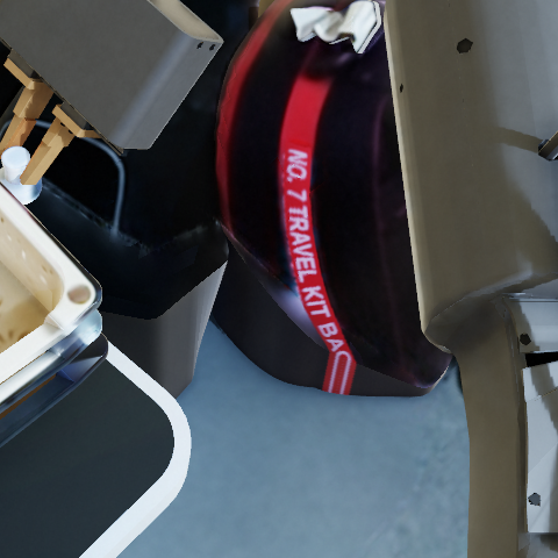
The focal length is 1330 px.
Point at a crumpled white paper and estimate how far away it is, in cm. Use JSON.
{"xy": [308, 21], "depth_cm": 150.3}
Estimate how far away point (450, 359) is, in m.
1.772
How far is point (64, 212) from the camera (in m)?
1.373
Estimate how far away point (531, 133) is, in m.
0.387
